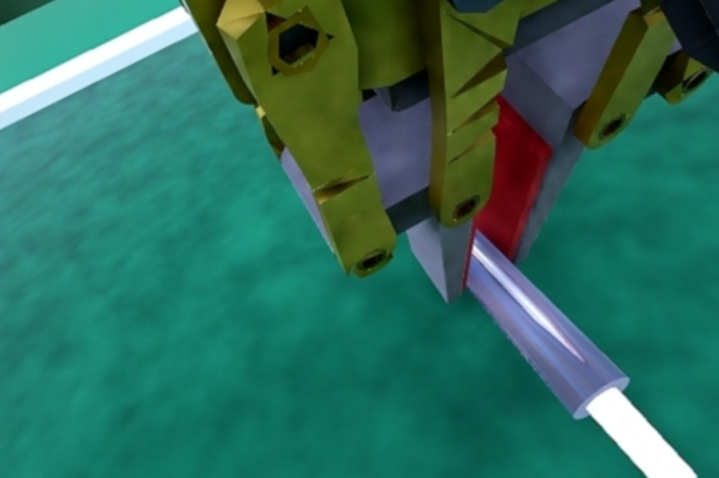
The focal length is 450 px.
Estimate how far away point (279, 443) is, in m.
0.15
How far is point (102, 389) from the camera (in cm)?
18.9
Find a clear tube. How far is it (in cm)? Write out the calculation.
Position in the image: (573, 361)
Edges: (550, 388), (594, 345)
Span in the image = √((594 - 550)² + (388 - 345)²) = 62 px
True span ≈ 1.5 cm
Depth = focal length × true span / span in the image = 450 × 1.5 / 62 = 10.9 cm
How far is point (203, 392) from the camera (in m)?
0.17
